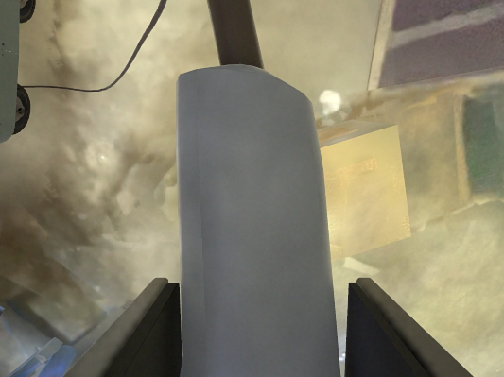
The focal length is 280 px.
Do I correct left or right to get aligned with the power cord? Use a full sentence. To reach the power cord, the hand has to go left.
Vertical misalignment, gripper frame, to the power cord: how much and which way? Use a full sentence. In the gripper frame, the vertical correction needed to align with the power cord is 21.3 cm up.
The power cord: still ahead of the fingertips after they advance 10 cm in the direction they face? yes
